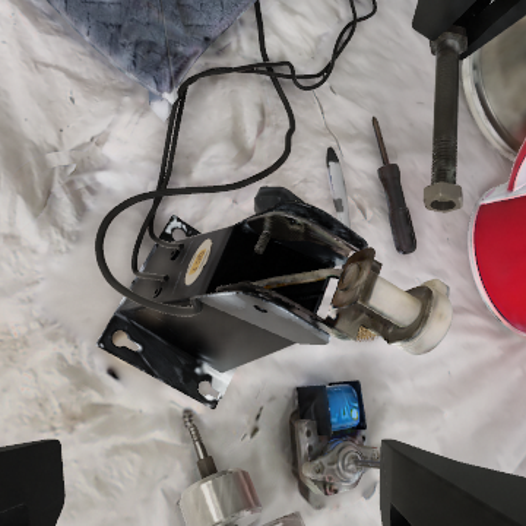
Figure out the length of the small blue coil motor @ column 333, row 452. (in cm) A rough figure will do. 8 centimetres
I want the one farther from the camera, the small blue coil motor @ column 333, row 452 or the small grey nut. the small blue coil motor
What's the spatial distance between the silver rotor @ column 241, row 501 and the small grey nut @ column 455, row 192 in cm? A rough figure will do. 26 centimetres
